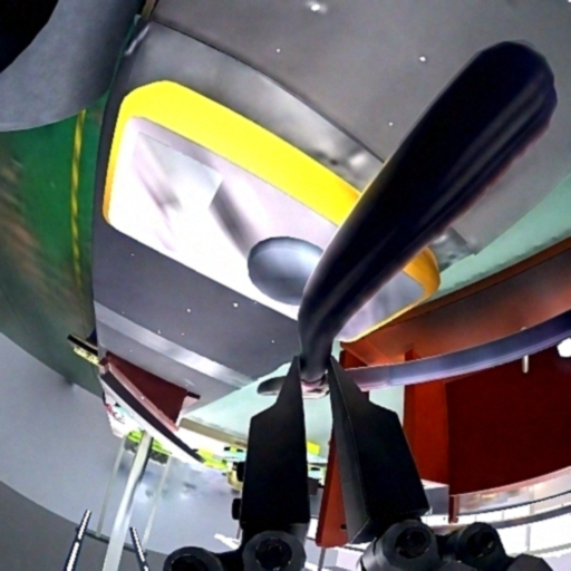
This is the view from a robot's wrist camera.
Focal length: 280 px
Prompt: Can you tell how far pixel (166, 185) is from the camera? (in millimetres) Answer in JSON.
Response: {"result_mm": 105}

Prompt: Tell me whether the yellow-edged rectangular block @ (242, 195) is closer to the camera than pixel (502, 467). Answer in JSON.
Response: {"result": true}

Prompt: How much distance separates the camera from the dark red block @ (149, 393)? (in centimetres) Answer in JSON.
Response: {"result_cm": 38.1}

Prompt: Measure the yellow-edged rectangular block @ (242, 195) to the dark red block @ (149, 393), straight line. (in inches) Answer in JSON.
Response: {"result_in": 15.4}

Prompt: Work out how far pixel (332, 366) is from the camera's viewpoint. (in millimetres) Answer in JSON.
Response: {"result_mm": 83}

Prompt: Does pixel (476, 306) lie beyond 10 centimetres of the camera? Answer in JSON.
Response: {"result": true}

